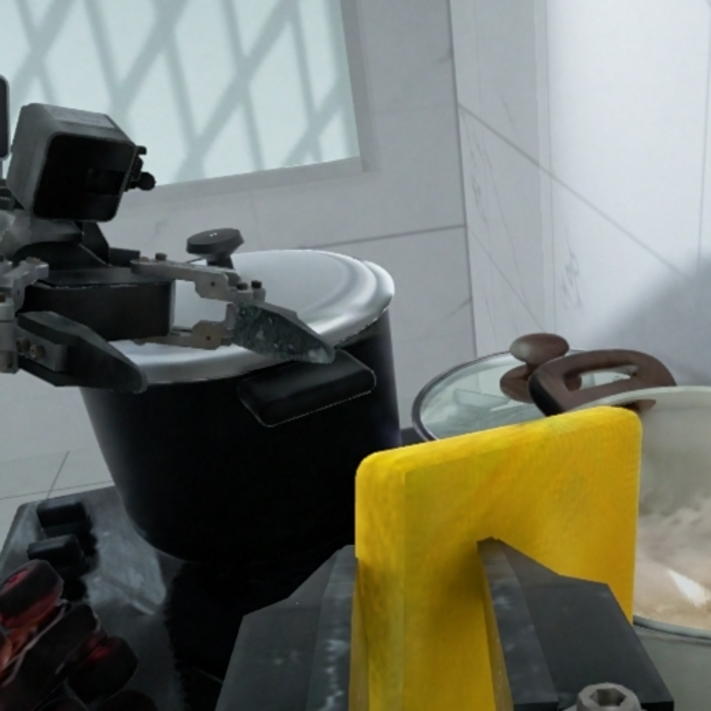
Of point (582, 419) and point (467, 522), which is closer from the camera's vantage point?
point (467, 522)

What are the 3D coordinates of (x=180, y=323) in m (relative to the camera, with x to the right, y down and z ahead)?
(-0.103, -0.018, 0.503)

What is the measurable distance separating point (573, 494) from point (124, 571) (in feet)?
1.76

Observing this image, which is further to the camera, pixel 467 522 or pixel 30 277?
pixel 30 277

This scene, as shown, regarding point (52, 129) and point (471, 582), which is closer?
point (471, 582)

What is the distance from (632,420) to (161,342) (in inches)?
10.67

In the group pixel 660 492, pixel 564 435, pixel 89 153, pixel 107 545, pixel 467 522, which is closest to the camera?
pixel 467 522

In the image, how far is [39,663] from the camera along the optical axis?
461 mm

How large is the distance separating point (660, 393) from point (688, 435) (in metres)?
0.03

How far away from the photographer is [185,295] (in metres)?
0.54

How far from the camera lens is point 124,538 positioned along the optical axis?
2.174ft

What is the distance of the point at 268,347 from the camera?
365 millimetres

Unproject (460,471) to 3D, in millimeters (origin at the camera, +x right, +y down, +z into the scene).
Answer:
(16, 18, 125)

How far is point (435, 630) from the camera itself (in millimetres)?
123

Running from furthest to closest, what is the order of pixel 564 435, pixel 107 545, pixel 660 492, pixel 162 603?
pixel 107 545 → pixel 162 603 → pixel 660 492 → pixel 564 435

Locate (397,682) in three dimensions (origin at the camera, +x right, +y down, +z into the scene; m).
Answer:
(0.006, 0.048, 0.120)

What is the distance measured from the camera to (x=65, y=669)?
472 millimetres

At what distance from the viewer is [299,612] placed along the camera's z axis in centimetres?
10.1

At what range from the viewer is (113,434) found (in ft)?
1.70

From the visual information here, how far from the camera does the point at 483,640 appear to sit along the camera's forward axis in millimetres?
133

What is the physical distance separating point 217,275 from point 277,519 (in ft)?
0.62

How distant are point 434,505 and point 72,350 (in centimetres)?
20.2

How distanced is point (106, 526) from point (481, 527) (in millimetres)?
605
